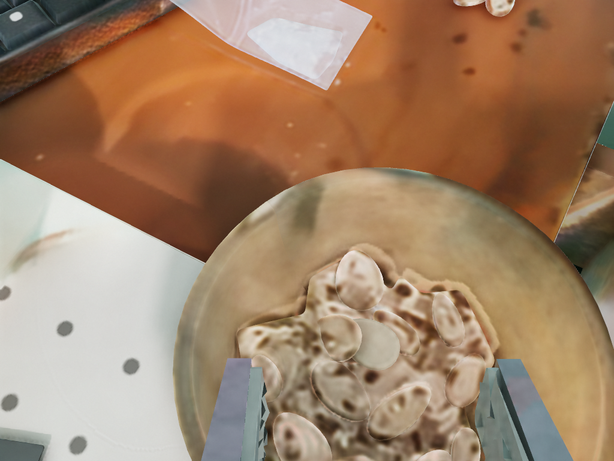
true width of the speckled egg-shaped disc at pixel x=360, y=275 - 13mm
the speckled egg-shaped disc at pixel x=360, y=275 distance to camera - 168mm
